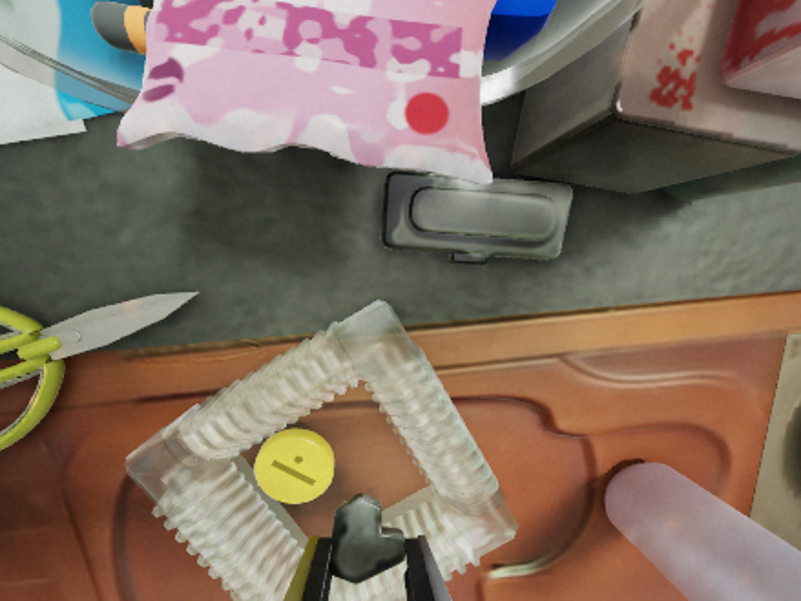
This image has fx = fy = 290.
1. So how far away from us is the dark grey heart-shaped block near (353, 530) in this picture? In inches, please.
5.9 in
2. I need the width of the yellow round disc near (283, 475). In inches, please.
1.8 in
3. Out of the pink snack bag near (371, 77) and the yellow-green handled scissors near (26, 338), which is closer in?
The pink snack bag
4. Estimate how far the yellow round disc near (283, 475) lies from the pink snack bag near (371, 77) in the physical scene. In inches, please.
7.4 in
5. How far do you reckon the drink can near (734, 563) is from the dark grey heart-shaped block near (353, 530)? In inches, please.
7.5 in
